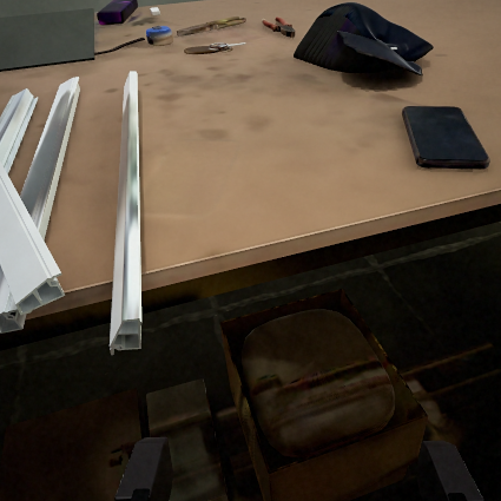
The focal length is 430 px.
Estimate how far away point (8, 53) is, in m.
0.825
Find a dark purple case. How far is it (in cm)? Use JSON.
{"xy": [127, 5], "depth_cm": 105.9}
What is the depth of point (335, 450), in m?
0.692
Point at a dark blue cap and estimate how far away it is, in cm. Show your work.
Pixel: (338, 31)
Endpoints: (311, 25), (416, 60)
Size in the image = √((416 − 311)² + (60 − 25)²) = 111 px
Real size ≈ 17.6 cm
Distance from the camera = focal length × real size ÷ size in the image = 430 × 17.6 ÷ 111 = 68.2 cm
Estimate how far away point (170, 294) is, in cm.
36.8
